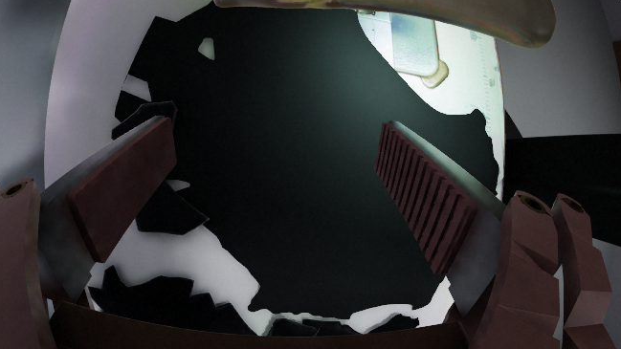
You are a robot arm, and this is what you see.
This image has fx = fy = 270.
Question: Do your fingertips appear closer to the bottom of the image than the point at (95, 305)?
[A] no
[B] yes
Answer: [A] no

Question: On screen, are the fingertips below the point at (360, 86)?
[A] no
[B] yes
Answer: [B] yes

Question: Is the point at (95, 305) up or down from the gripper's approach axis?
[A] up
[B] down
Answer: [B] down

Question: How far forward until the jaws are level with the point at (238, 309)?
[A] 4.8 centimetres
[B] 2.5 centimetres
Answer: [A] 4.8 centimetres

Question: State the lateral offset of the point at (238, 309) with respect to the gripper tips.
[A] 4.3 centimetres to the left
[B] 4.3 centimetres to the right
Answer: [A] 4.3 centimetres to the left

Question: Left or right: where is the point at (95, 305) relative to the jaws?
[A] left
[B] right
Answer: [A] left

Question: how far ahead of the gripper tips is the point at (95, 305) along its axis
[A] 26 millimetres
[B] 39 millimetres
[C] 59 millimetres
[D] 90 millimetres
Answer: [B] 39 millimetres

